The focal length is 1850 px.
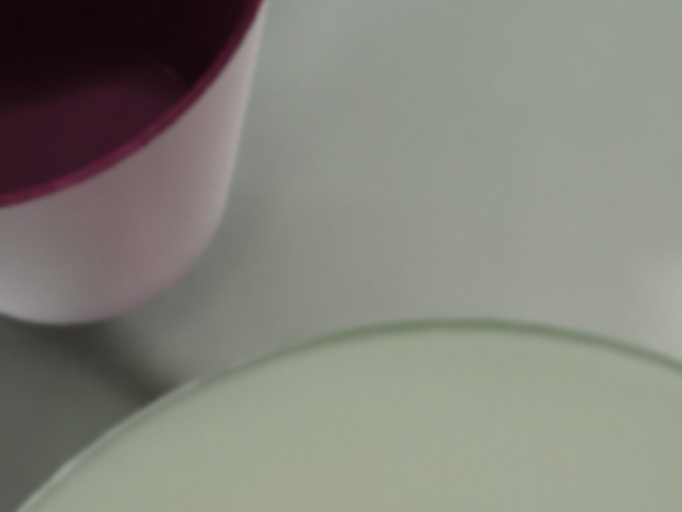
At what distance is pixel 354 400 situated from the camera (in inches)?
4.71

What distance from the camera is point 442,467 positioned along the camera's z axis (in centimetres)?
11.8

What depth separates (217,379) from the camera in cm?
12.1

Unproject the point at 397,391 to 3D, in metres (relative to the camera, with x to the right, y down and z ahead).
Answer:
(0.004, 0.009, 0.120)

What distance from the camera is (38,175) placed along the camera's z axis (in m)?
0.34

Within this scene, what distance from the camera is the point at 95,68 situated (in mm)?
349

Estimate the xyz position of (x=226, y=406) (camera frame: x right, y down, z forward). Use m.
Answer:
(-0.007, 0.010, 0.120)

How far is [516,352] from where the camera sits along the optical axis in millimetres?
121

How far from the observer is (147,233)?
28.1 centimetres

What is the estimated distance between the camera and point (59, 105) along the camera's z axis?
347 mm

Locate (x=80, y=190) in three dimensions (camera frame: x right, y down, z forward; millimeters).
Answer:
(-33, -8, 236)

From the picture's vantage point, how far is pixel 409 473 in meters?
0.12
